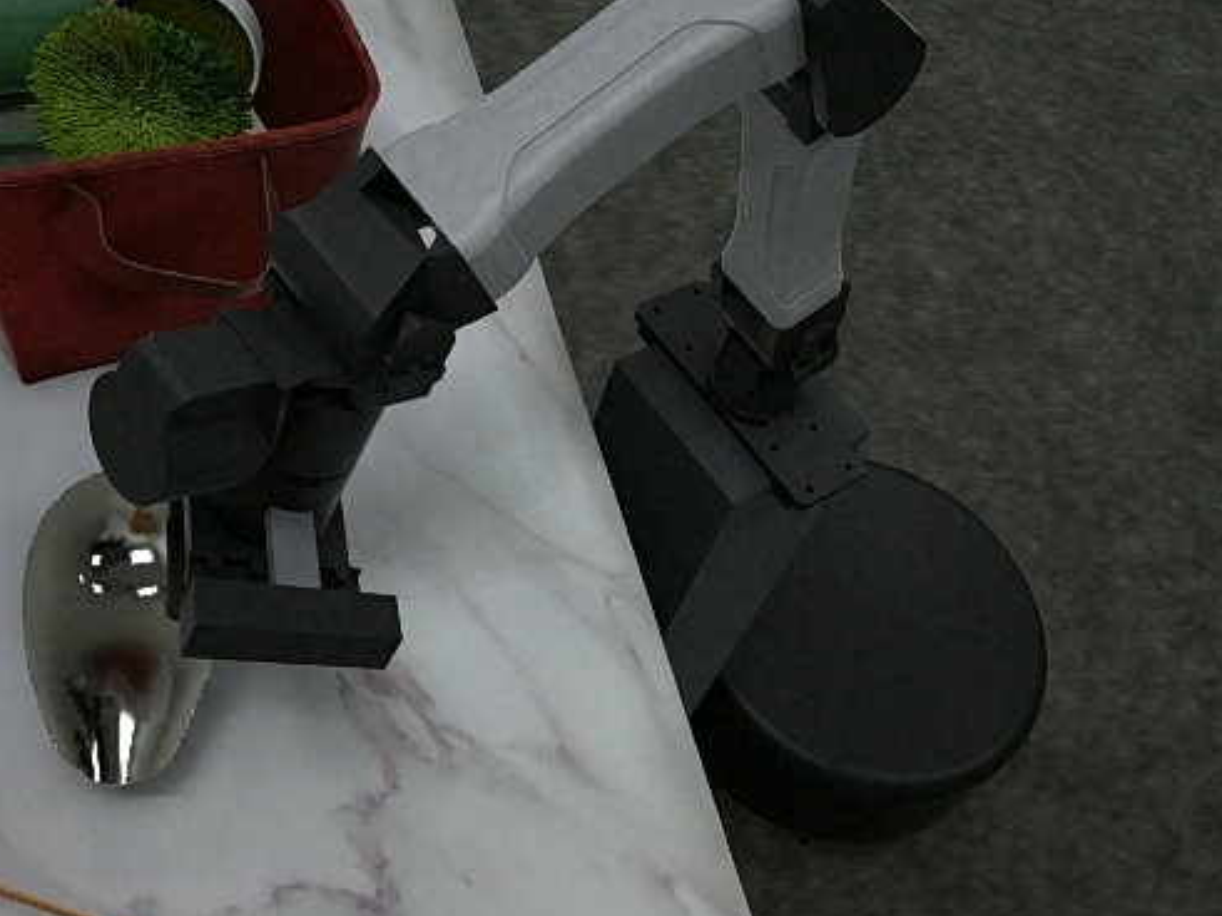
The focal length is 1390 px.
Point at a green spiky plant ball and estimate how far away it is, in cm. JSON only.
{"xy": [123, 95], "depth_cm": 76.4}
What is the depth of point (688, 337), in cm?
102.4
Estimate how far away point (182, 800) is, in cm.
73.8
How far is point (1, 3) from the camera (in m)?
0.77
